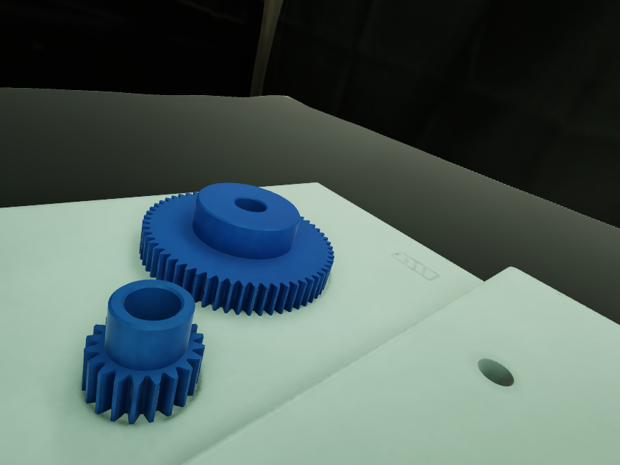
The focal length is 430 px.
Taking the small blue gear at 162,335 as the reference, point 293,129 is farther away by 295 millimeters.
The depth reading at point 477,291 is 140 millimeters.
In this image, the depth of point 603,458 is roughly 86 millimeters.
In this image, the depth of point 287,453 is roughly 70 millimeters.
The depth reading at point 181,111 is 314 millimeters.
